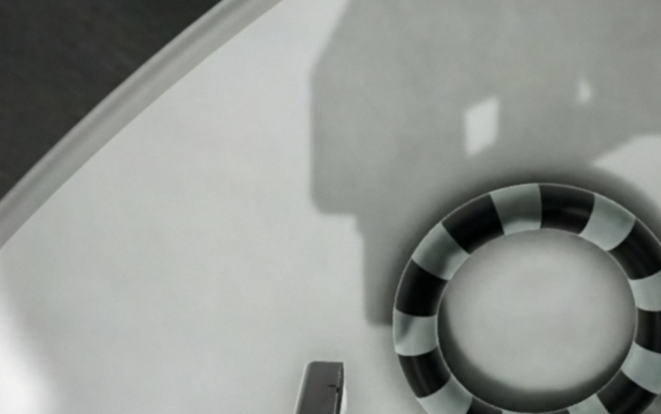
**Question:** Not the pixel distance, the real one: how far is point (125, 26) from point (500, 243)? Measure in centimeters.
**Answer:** Roughly 114.4 cm.

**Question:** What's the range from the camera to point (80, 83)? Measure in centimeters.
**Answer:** 125.8 cm or so.

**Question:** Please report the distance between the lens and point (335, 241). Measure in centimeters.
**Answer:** Looks like 17.9 cm.

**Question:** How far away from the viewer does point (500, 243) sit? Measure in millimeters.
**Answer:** I'd estimate 177 mm.

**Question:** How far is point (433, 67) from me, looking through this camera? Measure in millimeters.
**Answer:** It's about 169 mm away.

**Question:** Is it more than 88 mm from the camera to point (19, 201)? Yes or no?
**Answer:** Yes.

